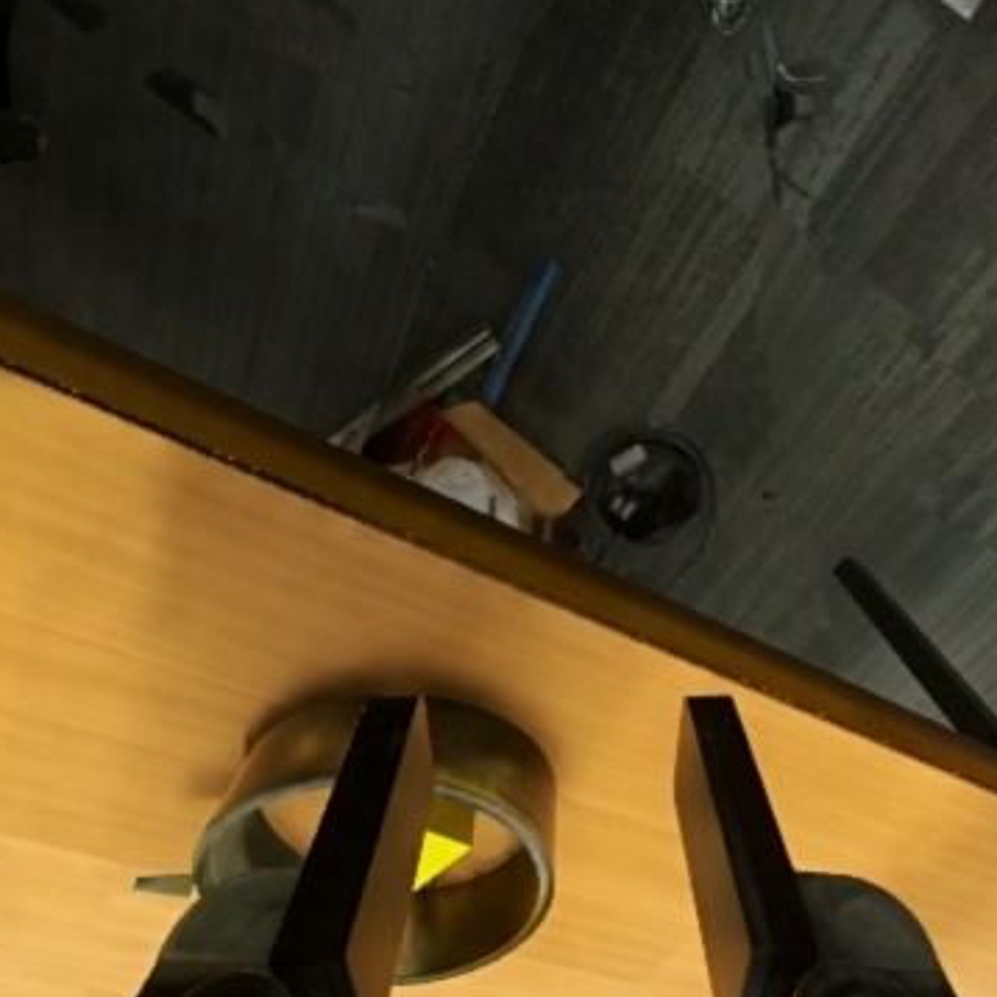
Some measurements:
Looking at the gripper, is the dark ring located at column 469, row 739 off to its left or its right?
left

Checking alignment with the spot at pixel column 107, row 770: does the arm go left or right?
left

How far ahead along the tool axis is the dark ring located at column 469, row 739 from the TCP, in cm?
3.3 cm

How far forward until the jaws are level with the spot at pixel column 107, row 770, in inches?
1.6 in

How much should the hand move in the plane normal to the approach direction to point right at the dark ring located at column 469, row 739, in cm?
2.0 cm to the left; 3.7 cm down

